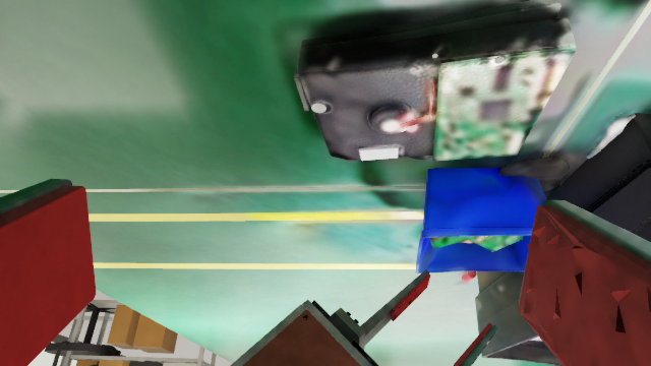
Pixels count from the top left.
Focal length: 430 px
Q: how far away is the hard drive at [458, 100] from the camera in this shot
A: 250mm
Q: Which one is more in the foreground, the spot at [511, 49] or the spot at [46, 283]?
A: the spot at [46, 283]
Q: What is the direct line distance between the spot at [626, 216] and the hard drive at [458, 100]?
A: 156mm
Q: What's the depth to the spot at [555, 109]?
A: 303mm
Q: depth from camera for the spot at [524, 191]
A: 356mm
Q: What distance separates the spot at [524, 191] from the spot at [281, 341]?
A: 229mm
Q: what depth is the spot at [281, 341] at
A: 299mm
